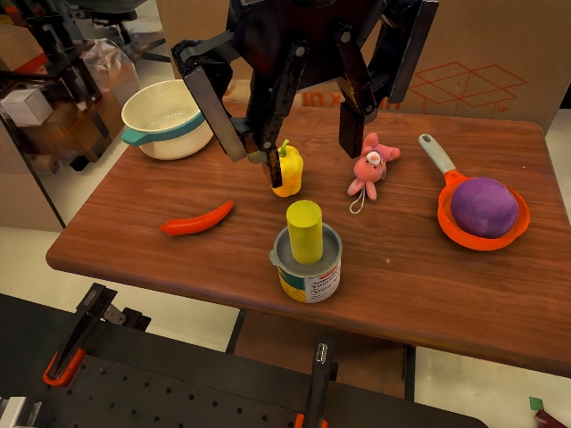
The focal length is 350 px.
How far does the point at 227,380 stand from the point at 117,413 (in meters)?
0.109

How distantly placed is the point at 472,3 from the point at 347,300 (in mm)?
410

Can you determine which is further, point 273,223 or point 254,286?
point 273,223

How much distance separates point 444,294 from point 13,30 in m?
1.765

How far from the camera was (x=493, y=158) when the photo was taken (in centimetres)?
46.1

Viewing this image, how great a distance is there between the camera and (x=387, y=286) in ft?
1.191

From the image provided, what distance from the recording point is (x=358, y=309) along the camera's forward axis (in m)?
0.351

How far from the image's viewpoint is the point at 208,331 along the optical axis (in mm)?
1142

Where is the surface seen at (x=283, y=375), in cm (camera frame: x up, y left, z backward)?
(-16.7, 0.2, -36.2)

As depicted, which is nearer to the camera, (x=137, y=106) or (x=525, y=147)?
(x=525, y=147)

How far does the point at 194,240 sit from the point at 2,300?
264 millimetres

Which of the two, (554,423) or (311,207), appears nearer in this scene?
(311,207)

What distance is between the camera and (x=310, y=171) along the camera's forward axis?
18.82 inches

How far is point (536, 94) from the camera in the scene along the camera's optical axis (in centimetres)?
50.2

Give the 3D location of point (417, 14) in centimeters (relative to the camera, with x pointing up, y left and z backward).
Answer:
(10.6, -7.0, -18.6)

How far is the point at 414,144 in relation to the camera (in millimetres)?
492

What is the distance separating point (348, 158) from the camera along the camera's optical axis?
48.7 centimetres

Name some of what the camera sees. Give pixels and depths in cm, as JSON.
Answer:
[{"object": "clamp", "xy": [89, 306], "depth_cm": 38.2}, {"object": "purple ball", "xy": [477, 204], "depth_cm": 35.1}, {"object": "pink plush rabbit", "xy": [374, 160], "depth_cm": 43.0}, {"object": "orange toy chili", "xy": [192, 225], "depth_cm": 41.7}]
